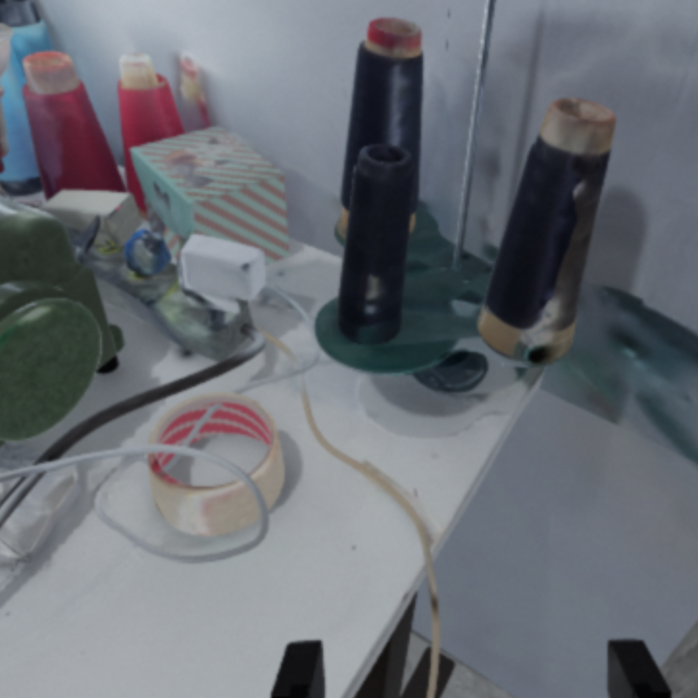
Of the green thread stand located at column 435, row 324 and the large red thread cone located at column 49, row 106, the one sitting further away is the large red thread cone.
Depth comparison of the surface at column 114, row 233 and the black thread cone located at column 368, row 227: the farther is the surface at column 114, row 233.
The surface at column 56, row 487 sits 494 mm from the camera.
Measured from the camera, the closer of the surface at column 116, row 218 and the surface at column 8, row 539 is the surface at column 8, row 539.
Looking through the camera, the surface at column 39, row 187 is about 801 mm away.
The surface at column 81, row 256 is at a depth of 529 mm.
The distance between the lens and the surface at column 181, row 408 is 500 mm.
